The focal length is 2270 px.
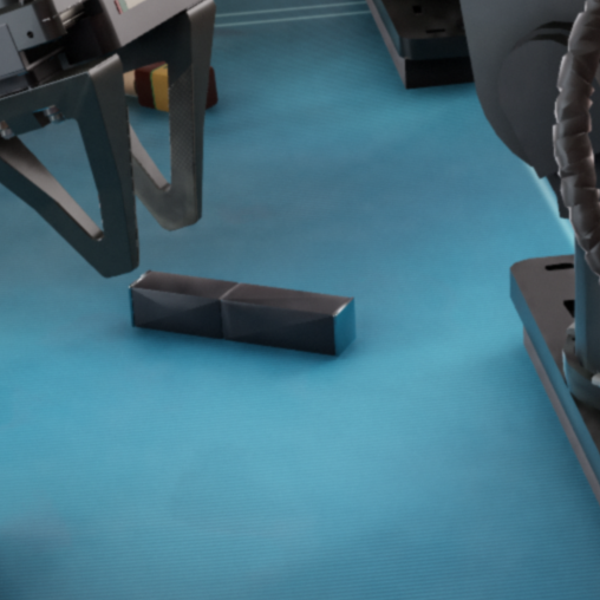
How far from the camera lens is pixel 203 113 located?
0.81 meters

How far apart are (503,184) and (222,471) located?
258 mm

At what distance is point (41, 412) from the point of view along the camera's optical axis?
76.8cm

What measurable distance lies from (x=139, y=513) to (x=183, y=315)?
127 millimetres

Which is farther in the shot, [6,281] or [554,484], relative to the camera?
[6,281]

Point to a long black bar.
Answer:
(304, 324)

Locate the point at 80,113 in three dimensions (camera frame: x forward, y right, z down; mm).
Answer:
(744, -72, -61)

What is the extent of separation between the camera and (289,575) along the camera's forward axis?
0.66 meters

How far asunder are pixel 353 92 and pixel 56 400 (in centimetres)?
32.2

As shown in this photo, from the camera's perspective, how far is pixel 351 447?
2.402ft

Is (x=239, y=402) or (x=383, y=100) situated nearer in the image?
(x=239, y=402)

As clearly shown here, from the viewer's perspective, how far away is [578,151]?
0.58 meters

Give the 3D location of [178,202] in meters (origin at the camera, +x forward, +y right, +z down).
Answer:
(0.818, -0.044, -0.035)

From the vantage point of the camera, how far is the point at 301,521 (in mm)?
690

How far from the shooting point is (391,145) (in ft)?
3.23

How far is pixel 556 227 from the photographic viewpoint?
0.89 metres

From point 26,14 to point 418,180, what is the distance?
0.26 meters
